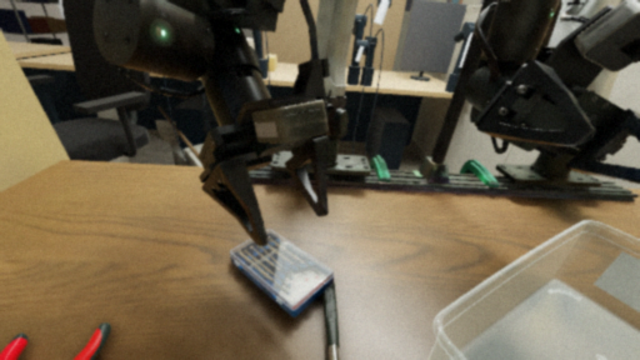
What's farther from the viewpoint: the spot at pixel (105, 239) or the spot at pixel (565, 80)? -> the spot at pixel (105, 239)
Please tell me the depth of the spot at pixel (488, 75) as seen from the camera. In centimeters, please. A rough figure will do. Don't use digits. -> thirty-three centimetres
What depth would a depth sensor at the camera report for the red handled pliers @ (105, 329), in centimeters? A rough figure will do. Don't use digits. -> twenty-seven centimetres
